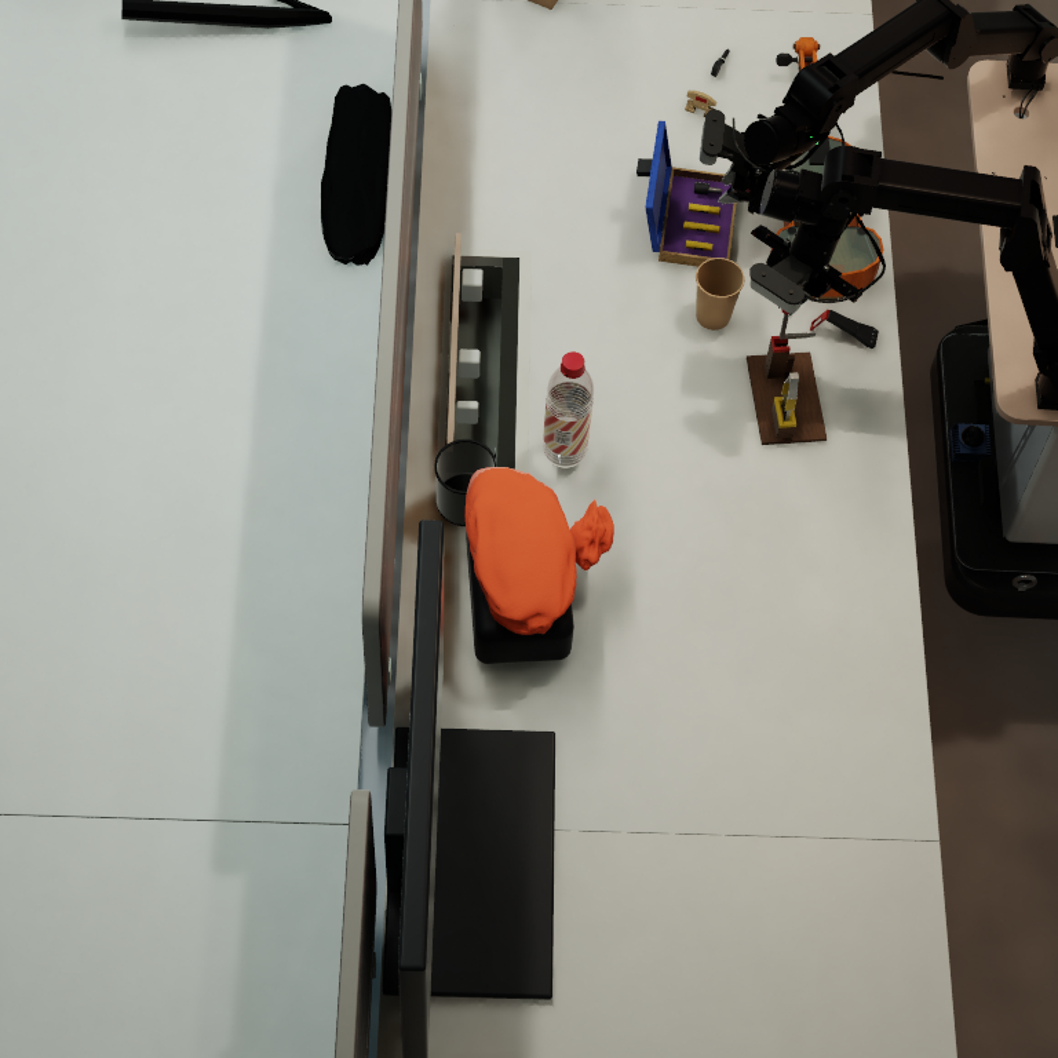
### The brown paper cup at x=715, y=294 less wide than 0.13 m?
yes

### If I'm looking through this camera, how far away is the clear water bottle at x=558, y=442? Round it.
approximately 3.1 m

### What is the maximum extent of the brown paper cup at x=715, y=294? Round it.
approximately 0.1 m

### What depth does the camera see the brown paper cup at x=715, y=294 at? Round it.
approximately 3.3 m

